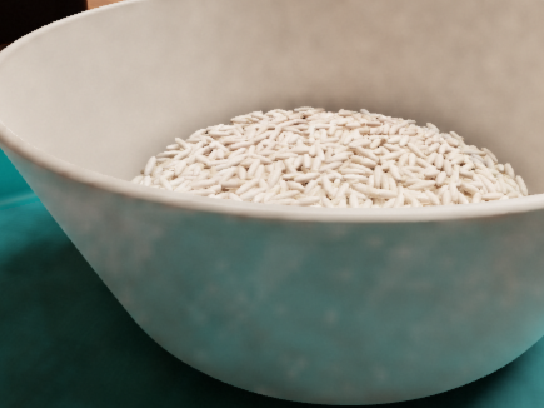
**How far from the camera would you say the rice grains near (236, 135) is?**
132 mm

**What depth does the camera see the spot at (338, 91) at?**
149 mm

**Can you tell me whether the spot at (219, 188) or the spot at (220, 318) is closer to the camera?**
The spot at (220, 318)

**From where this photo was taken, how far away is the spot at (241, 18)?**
139 mm

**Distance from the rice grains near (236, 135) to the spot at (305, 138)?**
19 mm

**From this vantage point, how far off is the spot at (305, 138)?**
126 mm

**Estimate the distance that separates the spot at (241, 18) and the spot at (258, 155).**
46 mm

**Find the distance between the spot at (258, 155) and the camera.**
118 mm

